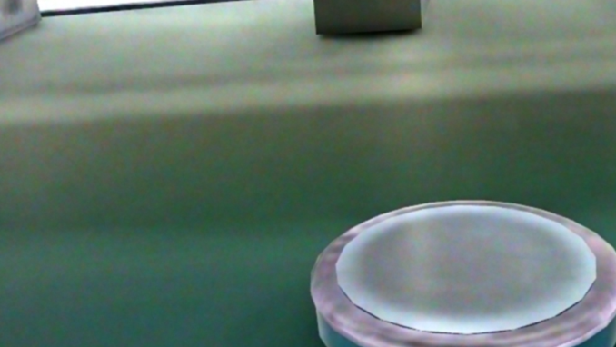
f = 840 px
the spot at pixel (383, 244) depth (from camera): 6.1 in
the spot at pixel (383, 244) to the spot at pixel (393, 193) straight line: 2.8 in
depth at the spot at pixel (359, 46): 14.6 in
